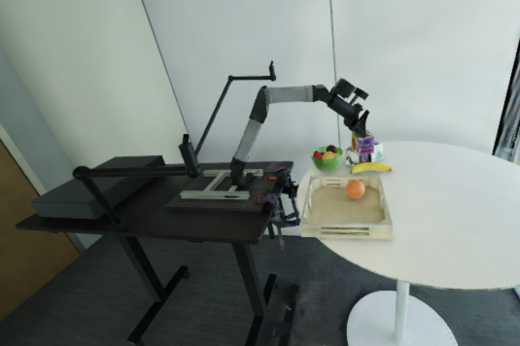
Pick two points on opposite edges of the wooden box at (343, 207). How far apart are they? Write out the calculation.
True size ≈ 28.0 cm
Edge pixels: (303, 207), (387, 207)
Apparent size = 387 - 303 = 84 px
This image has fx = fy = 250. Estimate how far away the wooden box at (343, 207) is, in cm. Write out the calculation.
Depth = focal length · true size / apparent size = 250 · 28.0 / 84 = 83.3 cm
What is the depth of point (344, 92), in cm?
94.1
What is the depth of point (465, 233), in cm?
73.0
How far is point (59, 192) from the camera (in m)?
1.184
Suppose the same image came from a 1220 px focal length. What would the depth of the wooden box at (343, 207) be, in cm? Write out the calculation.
Depth = focal length · true size / apparent size = 1220 · 28.0 / 84 = 406.7 cm
